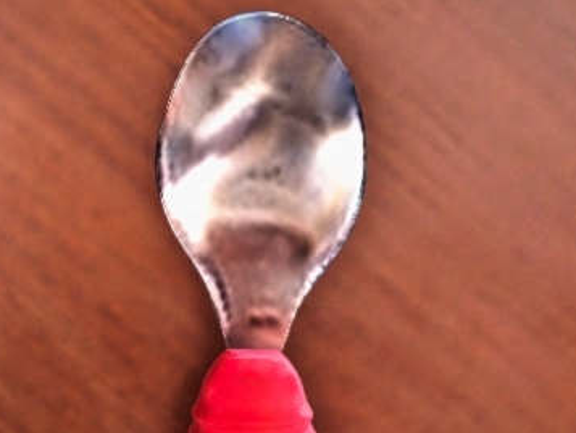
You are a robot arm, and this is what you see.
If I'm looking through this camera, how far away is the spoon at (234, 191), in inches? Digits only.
5.0

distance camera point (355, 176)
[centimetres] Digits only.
12.6

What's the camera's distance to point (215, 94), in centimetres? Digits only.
12.4

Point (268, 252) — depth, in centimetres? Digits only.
12.6

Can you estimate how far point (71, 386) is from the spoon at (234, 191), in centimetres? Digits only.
4.3

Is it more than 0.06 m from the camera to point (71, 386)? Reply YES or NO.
YES.

